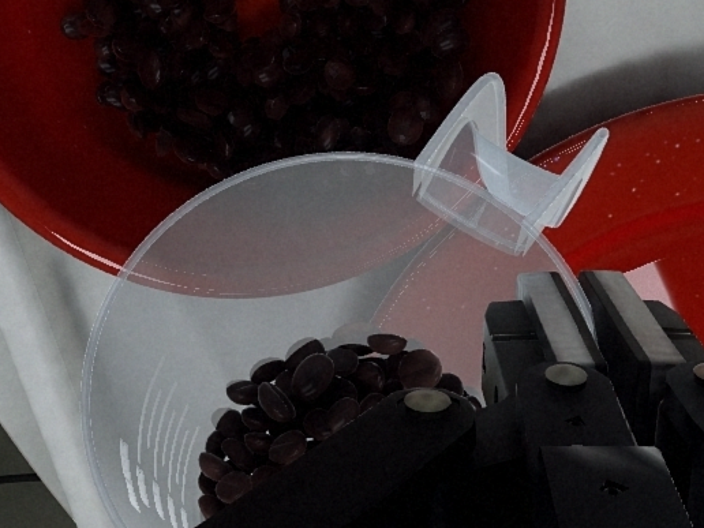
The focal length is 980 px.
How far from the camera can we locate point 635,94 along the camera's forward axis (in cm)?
29.9

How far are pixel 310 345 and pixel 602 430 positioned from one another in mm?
121

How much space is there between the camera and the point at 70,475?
31.1 cm

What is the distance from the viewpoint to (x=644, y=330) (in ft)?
0.471

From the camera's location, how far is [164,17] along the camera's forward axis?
27.6 centimetres

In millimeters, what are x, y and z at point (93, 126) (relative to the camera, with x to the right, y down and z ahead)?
(-75, -40, 282)

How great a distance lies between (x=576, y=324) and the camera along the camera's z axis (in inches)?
5.77

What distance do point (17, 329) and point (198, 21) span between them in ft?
0.352

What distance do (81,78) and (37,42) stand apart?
0.016 metres

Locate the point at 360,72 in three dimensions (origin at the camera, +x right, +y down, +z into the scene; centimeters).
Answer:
(0.3, -5.5, 28.2)

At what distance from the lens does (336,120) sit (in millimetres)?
271

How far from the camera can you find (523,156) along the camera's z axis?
305 millimetres

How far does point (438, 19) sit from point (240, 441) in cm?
12.2

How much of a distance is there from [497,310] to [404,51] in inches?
5.25

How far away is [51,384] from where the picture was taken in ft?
0.986

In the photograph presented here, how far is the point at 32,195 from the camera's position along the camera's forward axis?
9.92 inches

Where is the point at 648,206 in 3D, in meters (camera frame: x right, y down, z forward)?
(0.088, -0.017, 0.293)

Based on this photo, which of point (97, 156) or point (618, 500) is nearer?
point (618, 500)

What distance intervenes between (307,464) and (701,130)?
20.7cm

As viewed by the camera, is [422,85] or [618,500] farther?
[422,85]
